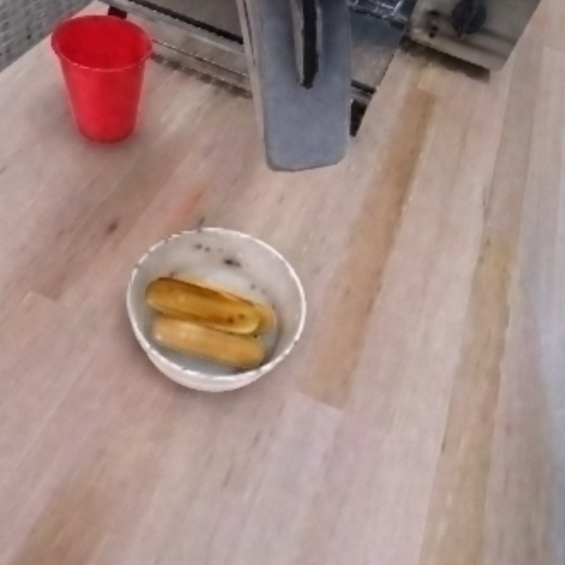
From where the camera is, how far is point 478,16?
59.6cm

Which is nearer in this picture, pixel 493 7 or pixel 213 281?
pixel 213 281

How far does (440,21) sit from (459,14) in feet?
0.08

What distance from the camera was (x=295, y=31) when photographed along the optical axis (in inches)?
7.63

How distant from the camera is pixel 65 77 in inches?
16.82

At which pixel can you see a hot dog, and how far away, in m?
(197, 341), 0.358 m

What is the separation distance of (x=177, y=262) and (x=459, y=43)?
17.31 inches

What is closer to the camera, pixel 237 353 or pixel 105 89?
pixel 237 353

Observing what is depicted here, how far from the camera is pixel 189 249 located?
15.24 inches

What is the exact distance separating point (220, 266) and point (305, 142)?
0.614 feet

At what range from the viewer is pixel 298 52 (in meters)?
0.19

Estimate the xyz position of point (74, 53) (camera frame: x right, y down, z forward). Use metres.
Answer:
(-0.171, -0.187, 0.449)

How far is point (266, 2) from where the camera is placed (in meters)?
0.20

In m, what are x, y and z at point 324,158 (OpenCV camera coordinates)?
(0.017, -0.052, 0.239)

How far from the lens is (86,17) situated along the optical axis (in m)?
0.44

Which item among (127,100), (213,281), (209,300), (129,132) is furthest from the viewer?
(129,132)

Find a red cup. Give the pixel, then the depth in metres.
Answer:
(96, 57), 0.466 metres

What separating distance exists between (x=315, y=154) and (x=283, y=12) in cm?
5.9

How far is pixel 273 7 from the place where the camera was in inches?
7.77
